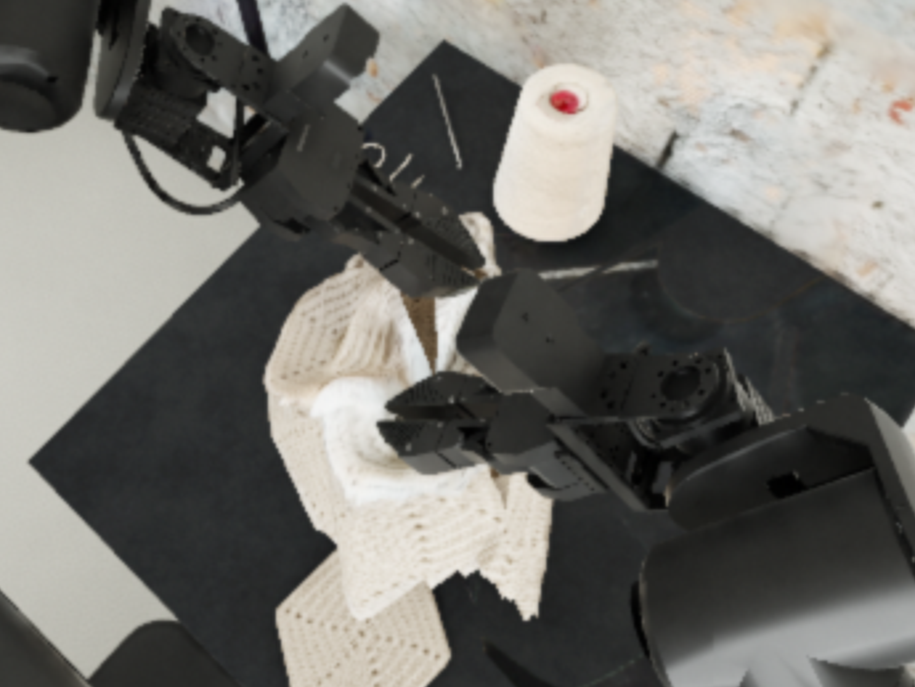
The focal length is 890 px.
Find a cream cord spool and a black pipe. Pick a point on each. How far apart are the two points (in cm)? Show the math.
Cream cord spool: pixel (560, 133), depth ~ 86.7 cm
Black pipe: pixel (247, 9), depth ~ 111.4 cm
Gap in the image plane ~ 41.4 cm
Depth gap = 111.4 - 86.7 = 24.7 cm
Straight-line distance = sqrt(gap in the image plane**2 + depth gap**2) = sqrt(41.4**2 + 24.7**2) = 48.2 cm
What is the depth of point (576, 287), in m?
0.995
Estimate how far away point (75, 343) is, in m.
1.827
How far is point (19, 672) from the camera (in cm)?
29.1
